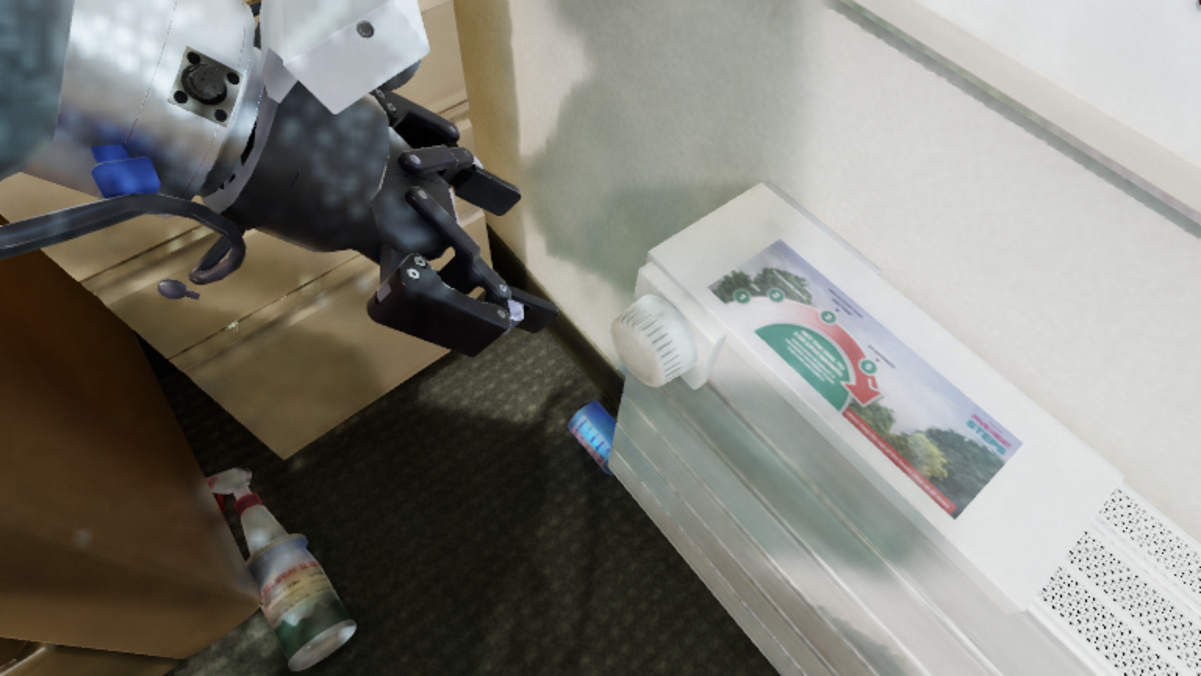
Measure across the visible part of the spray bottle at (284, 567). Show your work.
True span ≈ 29.6 cm
Opposite edges: (238, 468), (326, 655)
Span in the image = √((326 - 238)² + (655 - 468)²) = 207 px
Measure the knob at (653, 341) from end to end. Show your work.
True span ≈ 6.0 cm
Opposite edges: (630, 306), (677, 376)
Span in the image = √((677 - 630)² + (376 - 306)²) = 84 px
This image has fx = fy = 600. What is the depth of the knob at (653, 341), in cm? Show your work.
Depth = focal length × true span / span in the image = 600 × 6.0 / 84 = 42.9 cm
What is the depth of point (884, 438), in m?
0.364
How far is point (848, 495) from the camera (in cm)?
39.2
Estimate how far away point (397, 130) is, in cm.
34.0
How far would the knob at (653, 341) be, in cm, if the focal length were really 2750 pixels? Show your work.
Depth = focal length × true span / span in the image = 2750 × 6.0 / 84 = 196.4 cm
